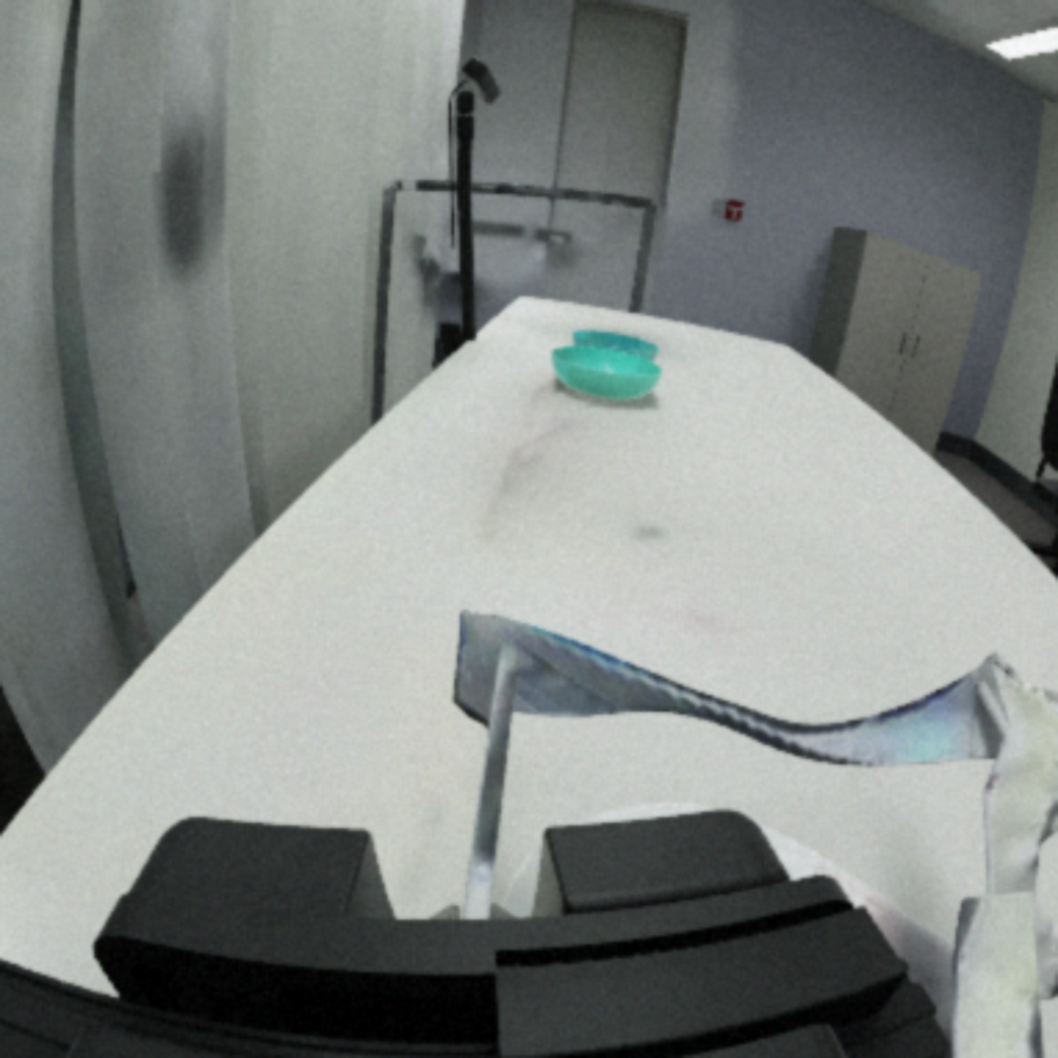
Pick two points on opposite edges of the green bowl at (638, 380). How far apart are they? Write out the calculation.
True size ≈ 13.9 cm
Opposite edges: (551, 364), (658, 382)
Apparent size = √((658 - 551)² + (382 - 364)²) = 109 px
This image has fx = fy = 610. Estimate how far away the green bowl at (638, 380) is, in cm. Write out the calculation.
Distance = focal length × true size / apparent size = 610 × 13.9 / 109 = 77.8 cm
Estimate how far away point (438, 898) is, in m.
0.19
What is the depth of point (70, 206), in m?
0.47
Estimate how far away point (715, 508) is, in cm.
50.8
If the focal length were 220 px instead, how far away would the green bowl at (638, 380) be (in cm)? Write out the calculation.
Distance = focal length × true size / apparent size = 220 × 13.9 / 109 = 28.1 cm
